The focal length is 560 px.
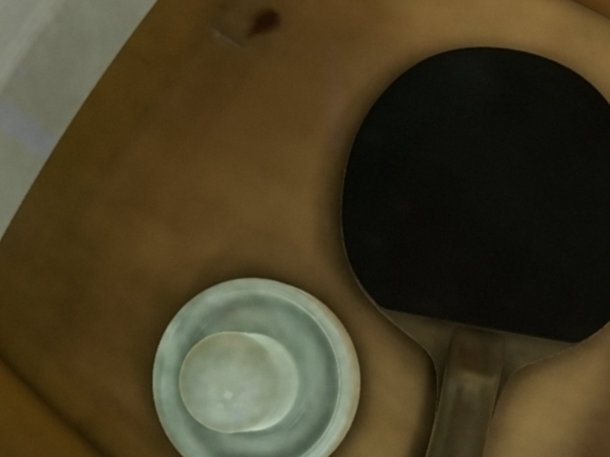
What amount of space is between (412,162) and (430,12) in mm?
104

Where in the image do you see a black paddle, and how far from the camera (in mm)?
(525, 187), 254 mm

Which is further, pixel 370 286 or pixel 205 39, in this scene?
pixel 205 39

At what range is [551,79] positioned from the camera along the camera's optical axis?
268mm

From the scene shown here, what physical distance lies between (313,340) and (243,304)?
0.039 m

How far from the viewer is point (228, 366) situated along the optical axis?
210 millimetres

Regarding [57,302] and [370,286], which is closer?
[370,286]

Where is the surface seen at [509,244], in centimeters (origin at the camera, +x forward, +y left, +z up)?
(24.8, -9.5, -0.6)

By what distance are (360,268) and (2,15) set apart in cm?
18.4

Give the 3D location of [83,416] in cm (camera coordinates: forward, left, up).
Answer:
(28.6, 12.6, -10.5)

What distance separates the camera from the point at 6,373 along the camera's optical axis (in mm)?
296

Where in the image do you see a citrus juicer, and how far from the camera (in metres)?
(237, 407), 0.207 metres

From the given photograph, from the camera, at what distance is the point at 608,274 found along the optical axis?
0.767ft

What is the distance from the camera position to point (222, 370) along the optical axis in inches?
8.22

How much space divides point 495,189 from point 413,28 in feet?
0.366

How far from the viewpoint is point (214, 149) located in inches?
12.23

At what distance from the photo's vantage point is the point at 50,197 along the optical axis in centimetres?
32.9

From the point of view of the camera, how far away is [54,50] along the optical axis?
0.522 ft

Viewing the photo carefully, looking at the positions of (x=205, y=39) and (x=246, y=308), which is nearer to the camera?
(x=246, y=308)
